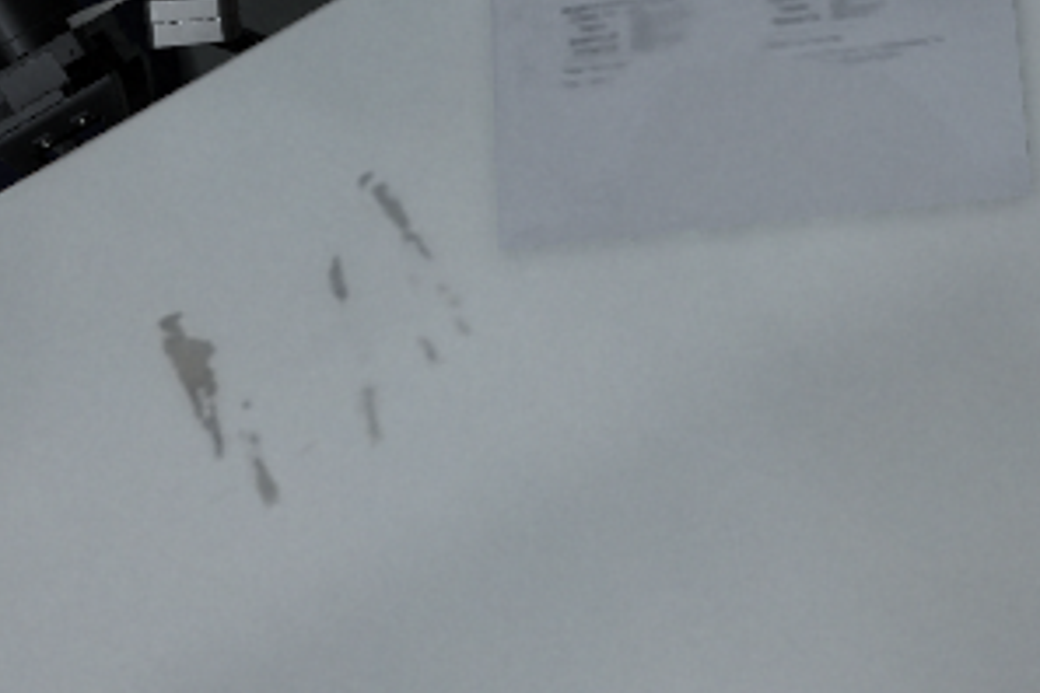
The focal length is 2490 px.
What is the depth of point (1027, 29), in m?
0.970
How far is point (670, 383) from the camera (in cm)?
95.8
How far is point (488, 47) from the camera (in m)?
1.010
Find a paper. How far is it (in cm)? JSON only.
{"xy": [653, 113], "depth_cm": 98.7}
